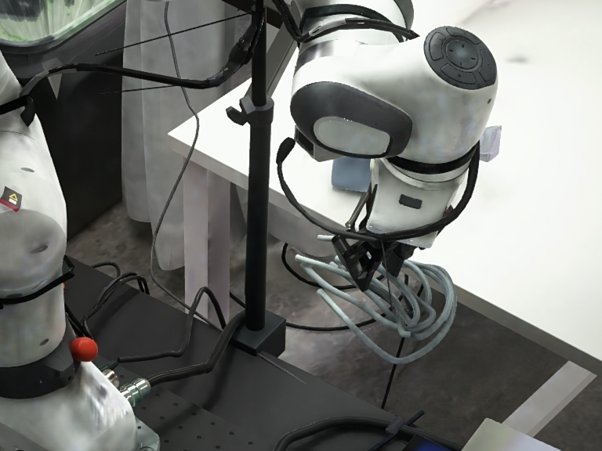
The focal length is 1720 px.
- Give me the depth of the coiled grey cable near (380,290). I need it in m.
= 1.8
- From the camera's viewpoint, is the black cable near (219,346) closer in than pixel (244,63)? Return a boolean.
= False
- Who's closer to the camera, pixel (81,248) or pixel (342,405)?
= pixel (342,405)
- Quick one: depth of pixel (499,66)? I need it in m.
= 2.5
